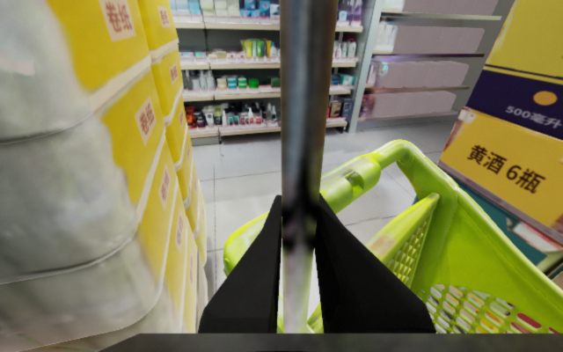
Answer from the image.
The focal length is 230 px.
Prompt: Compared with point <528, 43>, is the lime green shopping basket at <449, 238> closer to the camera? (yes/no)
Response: Yes

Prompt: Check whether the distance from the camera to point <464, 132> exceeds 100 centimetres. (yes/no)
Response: No

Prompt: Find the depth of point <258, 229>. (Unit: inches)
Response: Approximately 9 inches

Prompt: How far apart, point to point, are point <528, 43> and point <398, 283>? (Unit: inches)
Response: Approximately 32 inches

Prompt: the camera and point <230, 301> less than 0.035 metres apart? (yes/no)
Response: No

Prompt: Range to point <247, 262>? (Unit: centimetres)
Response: Approximately 8 centimetres

